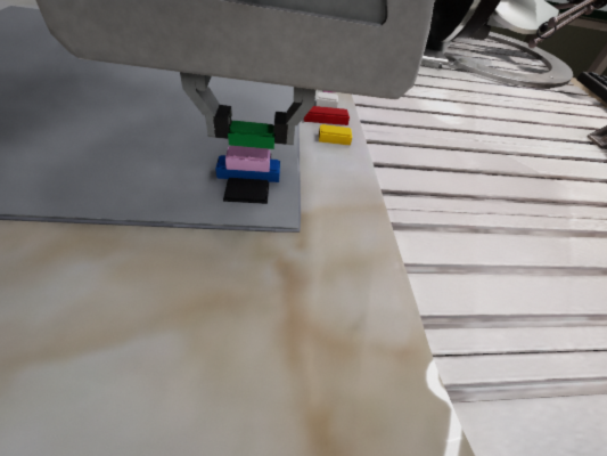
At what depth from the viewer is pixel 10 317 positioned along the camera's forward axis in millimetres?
171

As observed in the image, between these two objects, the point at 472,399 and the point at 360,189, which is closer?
the point at 472,399

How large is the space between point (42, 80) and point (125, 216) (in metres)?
0.22

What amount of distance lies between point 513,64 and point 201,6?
623 millimetres

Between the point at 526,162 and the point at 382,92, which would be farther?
the point at 526,162

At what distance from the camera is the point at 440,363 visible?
171 mm

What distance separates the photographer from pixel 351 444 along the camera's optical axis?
137mm

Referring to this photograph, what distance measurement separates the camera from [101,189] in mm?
234

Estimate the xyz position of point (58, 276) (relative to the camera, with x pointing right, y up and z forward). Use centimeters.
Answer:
(-13.6, -2.7, 18.9)

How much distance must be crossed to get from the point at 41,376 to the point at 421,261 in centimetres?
21.8

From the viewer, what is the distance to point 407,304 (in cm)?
19.3

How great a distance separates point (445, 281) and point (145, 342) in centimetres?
18.3

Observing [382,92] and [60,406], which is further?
[382,92]

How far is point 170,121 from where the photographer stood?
0.30m

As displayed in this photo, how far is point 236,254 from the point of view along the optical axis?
21.0 cm

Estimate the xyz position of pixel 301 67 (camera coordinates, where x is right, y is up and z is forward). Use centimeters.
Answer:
(-0.1, 9.2, 18.2)

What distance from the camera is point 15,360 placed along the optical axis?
0.517ft
